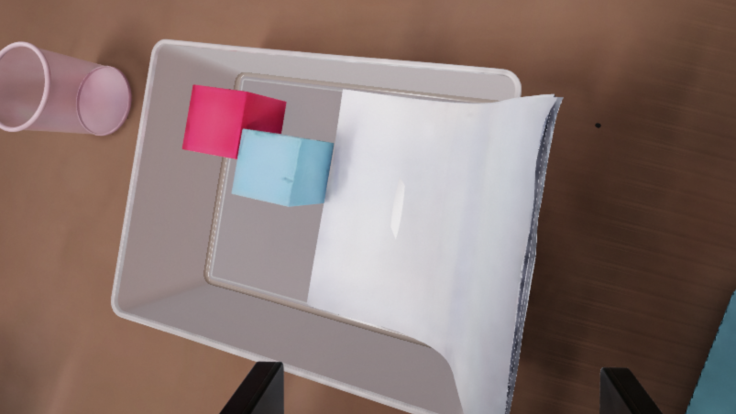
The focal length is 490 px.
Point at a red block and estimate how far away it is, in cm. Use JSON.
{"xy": [236, 113], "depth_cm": 44.4}
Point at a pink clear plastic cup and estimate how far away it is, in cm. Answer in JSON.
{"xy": [71, 102], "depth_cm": 50.1}
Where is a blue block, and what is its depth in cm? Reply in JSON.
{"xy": [299, 164], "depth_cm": 42.8}
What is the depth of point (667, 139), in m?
0.394
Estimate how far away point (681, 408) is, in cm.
37.7
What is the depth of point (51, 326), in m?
0.582
